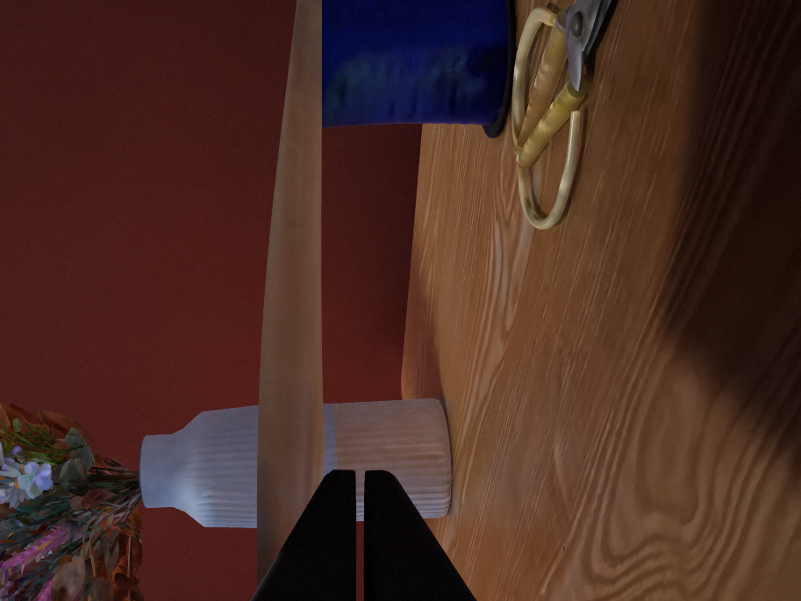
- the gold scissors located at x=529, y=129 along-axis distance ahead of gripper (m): 0.29
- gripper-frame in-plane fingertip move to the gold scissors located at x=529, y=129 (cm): right 8 / down 4
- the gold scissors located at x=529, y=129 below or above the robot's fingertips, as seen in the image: above
